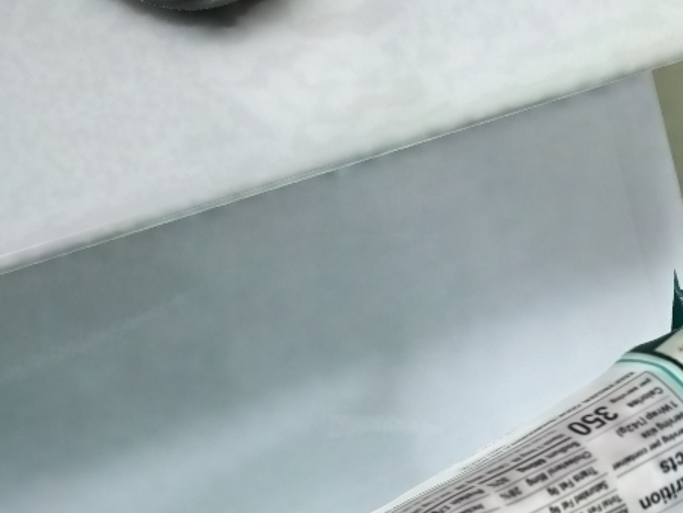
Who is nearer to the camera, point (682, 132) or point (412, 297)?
Point (412, 297).
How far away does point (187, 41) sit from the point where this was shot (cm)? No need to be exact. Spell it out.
Forty-six centimetres.
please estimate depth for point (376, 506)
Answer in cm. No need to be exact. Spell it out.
Fifty-four centimetres.
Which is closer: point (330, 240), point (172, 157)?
Point (172, 157).
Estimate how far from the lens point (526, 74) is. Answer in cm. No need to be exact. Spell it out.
Forty-nine centimetres.
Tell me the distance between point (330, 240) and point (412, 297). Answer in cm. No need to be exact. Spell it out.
Three centimetres.
